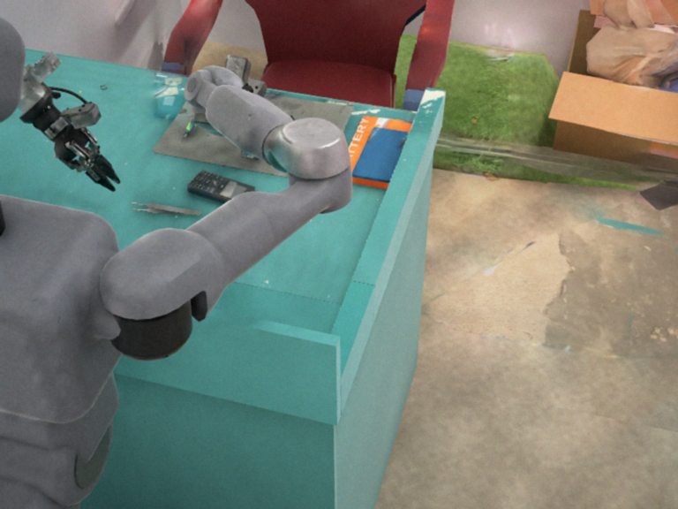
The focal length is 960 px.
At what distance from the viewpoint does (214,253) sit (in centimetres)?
115.9

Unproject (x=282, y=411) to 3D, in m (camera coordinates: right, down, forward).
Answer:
(-0.089, 0.245, 1.509)

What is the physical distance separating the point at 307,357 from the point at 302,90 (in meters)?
1.413

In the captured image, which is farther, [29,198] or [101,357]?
[29,198]

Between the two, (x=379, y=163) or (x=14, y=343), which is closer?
(x=14, y=343)

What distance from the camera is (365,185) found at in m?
1.856

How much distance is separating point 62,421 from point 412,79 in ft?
4.370

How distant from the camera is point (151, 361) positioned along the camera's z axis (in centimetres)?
151.8

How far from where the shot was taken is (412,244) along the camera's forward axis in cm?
200.5

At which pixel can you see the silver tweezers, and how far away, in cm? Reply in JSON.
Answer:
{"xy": [174, 209], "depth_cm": 179.6}

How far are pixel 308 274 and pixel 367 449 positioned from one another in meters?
0.453

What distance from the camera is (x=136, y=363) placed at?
153.3cm

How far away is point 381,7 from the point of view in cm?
264.0

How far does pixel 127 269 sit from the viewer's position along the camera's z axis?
109.4 centimetres

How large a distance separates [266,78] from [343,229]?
1073mm

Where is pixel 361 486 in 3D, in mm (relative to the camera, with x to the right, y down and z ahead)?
(46, 470, 1957)

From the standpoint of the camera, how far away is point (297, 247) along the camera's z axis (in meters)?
1.733

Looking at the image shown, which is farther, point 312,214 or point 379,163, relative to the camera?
point 379,163

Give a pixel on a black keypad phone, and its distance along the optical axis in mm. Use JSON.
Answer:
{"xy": [214, 193], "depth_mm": 1818}
